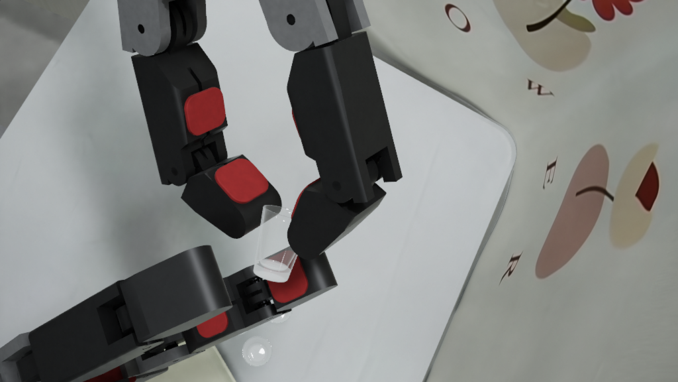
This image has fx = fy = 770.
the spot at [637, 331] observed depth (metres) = 0.511
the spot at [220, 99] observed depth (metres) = 0.511
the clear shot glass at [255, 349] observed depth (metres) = 0.879
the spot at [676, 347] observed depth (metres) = 0.457
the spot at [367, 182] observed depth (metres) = 0.428
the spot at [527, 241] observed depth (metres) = 0.808
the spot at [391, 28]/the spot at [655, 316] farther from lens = spot at [391, 28]
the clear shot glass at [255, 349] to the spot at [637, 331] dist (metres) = 0.479
